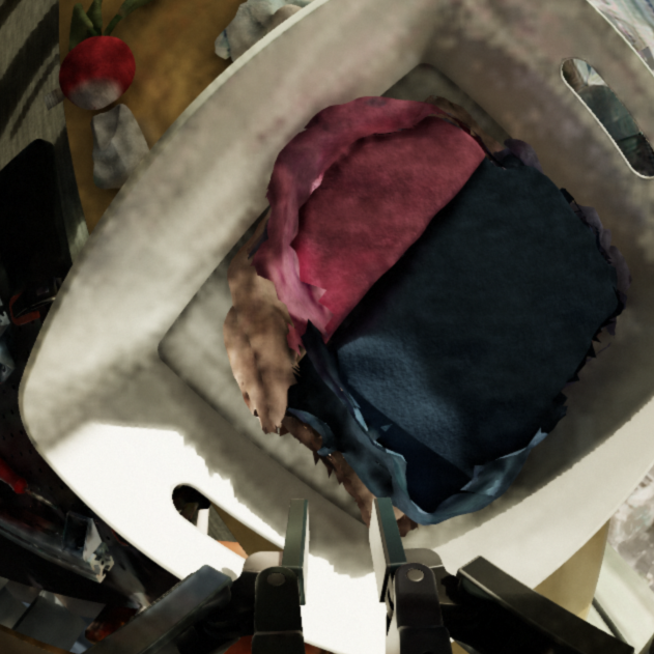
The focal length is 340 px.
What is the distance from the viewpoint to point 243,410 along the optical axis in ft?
0.92

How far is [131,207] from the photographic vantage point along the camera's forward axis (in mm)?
112

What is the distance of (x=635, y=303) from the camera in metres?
0.20

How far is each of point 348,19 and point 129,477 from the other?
0.856 feet

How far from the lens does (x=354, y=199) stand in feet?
0.53

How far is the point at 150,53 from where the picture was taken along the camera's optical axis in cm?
22.9

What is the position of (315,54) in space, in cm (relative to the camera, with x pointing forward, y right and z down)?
(12.3, -0.5, -12.7)

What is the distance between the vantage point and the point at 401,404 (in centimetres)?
17.8

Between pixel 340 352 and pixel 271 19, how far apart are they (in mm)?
257

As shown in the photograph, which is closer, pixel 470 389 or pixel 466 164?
pixel 466 164

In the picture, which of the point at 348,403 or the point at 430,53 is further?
the point at 430,53

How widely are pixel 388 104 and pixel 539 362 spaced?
0.18m

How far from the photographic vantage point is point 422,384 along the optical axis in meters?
0.18

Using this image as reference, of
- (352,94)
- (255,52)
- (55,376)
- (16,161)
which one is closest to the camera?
(255,52)

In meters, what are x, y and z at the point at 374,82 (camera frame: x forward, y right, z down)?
(0.204, 0.036, -0.180)

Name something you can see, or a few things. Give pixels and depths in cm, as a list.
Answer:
- dark blue cloth [473,282]: 16.5 cm
- red plush radish [105,69]: 18.2 cm
- magenta cloth [318,263]: 16.6 cm

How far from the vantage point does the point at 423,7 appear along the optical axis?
0.14 m

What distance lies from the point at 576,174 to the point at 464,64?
12.9 cm
